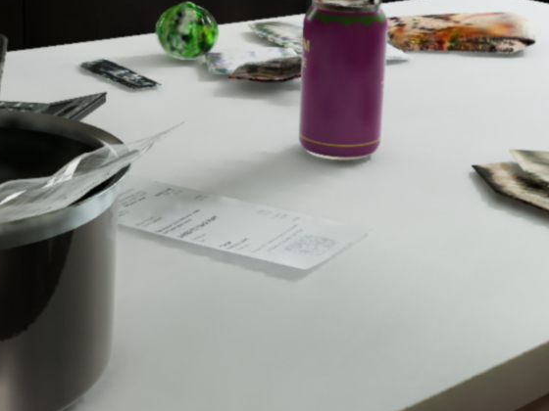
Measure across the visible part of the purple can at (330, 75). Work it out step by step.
Physical size: about 6.5 cm
Endpoints: (301, 74), (384, 78)
Apparent size = sqrt((384 - 301)^2 + (78 - 74)^2) = 83 px
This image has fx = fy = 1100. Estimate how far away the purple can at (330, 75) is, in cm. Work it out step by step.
Depth = focal length * physical size / apparent size = 1100 * 6.5 / 83 = 86.1 cm
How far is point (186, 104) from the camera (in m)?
1.004
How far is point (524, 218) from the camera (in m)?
0.761
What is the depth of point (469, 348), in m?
0.577
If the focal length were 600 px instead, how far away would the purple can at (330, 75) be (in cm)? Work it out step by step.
Depth = focal length * physical size / apparent size = 600 * 6.5 / 83 = 47.0 cm
